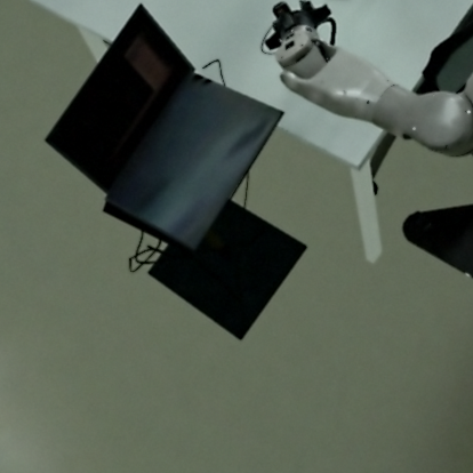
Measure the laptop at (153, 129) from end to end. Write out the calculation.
True size: about 39.0 cm
Endpoints: (85, 82), (237, 188)
Size in the image = sqrt((237 - 85)^2 + (188 - 82)^2) = 185 px
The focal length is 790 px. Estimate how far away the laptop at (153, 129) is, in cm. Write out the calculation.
Distance from the camera = focal length * true size / size in the image = 790 * 39.0 / 185 = 166.5 cm
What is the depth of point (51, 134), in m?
1.600
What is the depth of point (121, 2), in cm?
221.0
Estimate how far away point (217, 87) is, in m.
1.796
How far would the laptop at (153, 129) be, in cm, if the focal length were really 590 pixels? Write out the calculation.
Distance from the camera = focal length * true size / size in the image = 590 * 39.0 / 185 = 124.4 cm
